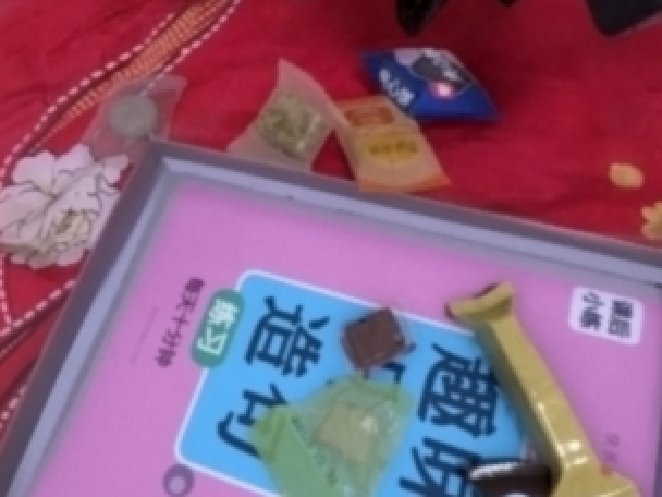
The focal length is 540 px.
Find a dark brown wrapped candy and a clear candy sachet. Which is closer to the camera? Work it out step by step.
Dark brown wrapped candy: at (382, 328), depth ≈ 27.8 cm
Clear candy sachet: at (109, 134), depth ≈ 34.5 cm
Depths: 27.8 < 34.5
Closer: dark brown wrapped candy
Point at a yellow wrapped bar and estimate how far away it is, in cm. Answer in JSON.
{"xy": [547, 428], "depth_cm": 24.5}
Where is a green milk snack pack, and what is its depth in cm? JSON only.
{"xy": [347, 469], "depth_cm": 26.0}
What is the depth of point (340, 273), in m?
0.312
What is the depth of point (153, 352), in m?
0.305
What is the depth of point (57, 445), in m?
0.289
